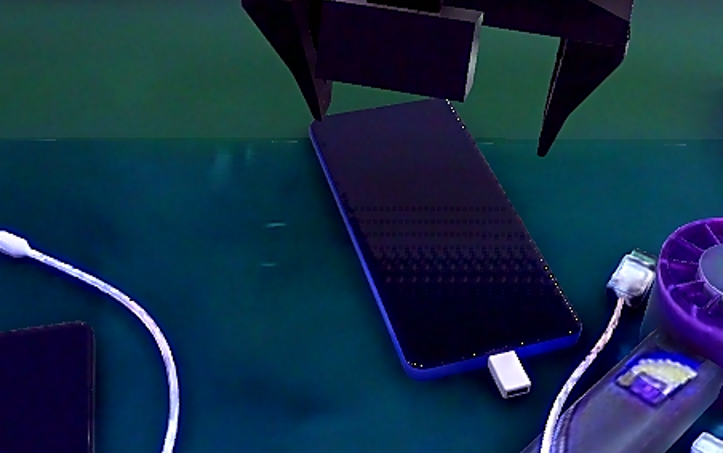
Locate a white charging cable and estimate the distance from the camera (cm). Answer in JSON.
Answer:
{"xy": [18, 248], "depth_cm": 43.6}

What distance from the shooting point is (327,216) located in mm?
463

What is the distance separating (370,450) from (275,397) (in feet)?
0.138

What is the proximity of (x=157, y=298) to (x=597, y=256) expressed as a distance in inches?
7.41

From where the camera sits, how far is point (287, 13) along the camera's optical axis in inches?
14.01

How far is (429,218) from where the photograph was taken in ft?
1.472

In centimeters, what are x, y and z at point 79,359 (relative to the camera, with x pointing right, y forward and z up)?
(-10.5, 39.1, -4.9)

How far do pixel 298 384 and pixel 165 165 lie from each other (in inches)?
5.70

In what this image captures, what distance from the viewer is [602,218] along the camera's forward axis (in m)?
0.464

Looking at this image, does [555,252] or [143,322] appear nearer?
[143,322]

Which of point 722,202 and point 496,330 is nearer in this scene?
point 496,330

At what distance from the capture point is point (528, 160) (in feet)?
1.618

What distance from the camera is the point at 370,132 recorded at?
1.614ft

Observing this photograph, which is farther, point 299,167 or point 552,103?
point 299,167

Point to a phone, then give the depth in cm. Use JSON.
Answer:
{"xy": [451, 263], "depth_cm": 42.9}

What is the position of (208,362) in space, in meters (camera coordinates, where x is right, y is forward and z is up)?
(-0.059, 0.402, -0.052)

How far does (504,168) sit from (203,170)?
0.467ft

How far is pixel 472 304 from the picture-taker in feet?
1.352

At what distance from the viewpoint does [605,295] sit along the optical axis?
0.430m
